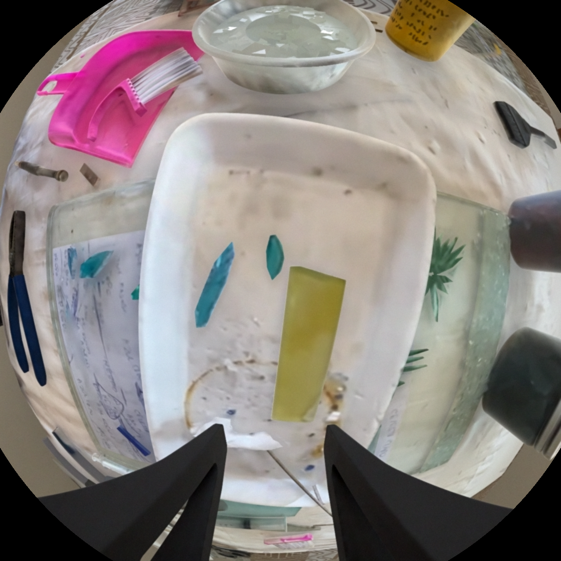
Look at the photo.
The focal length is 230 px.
How far away does the pink brush near x=174, y=75 sit from the point where this was shot?
1. 2.7 cm
2. 5.1 cm
3. 9.9 cm

3. 9.9 cm

distance camera pixel x=323, y=350
1. 25.0 cm
2. 11.7 cm
3. 53.5 cm
4. 114.5 cm

2. 11.7 cm

What depth would a depth sensor at the camera report for the yellow strip near x=295, y=360?
1. 11.7 cm
2. 2.3 cm
3. 6.8 cm
4. 3.9 cm

1. 11.7 cm

distance the pink brush near x=174, y=75 and pixel x=356, y=314
1. 20.2 cm
2. 33.0 cm
3. 53.7 cm

1. 20.2 cm

